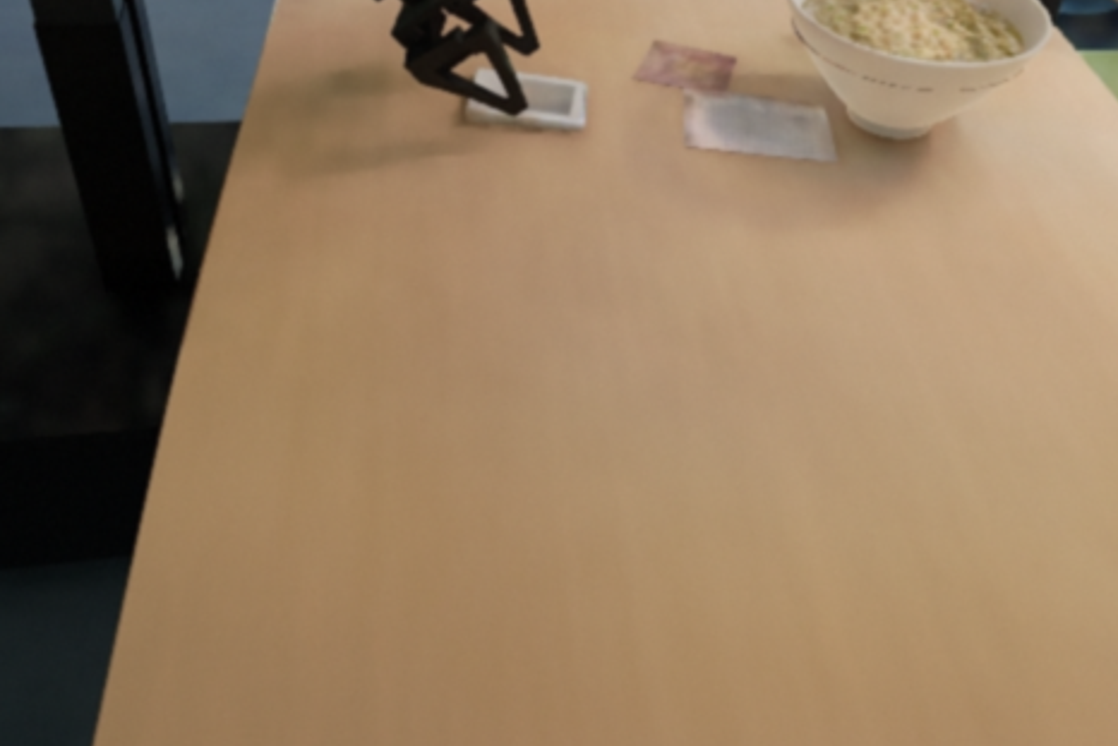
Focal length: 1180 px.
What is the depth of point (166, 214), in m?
1.378
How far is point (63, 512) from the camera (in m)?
1.300
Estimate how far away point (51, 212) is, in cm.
150.1
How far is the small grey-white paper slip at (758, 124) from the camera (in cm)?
93.4
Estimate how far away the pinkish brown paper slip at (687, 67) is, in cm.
99.6
